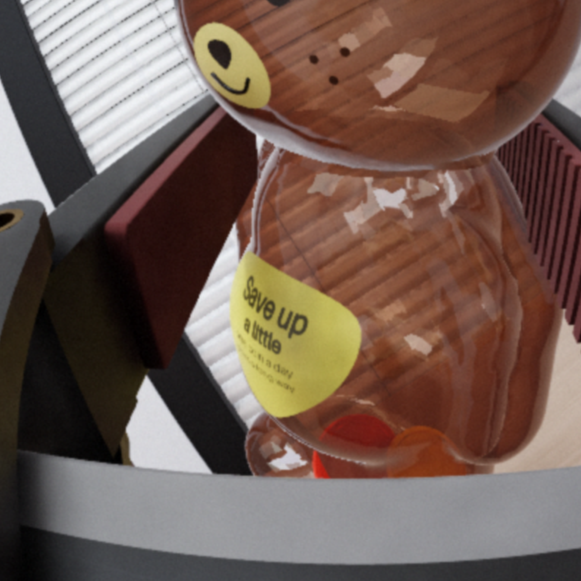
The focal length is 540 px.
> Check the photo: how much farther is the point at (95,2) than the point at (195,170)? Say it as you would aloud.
Four hundred eighty-one millimetres.
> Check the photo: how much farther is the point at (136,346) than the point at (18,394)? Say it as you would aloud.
Thirty-five millimetres.
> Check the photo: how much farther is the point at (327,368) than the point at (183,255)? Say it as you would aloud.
Twenty-two millimetres.
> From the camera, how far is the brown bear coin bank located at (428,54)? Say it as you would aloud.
Sixty-one millimetres.
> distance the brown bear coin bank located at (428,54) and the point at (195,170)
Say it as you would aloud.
Thirty-nine millimetres.
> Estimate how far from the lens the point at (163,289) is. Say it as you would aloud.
Sixty-nine millimetres.
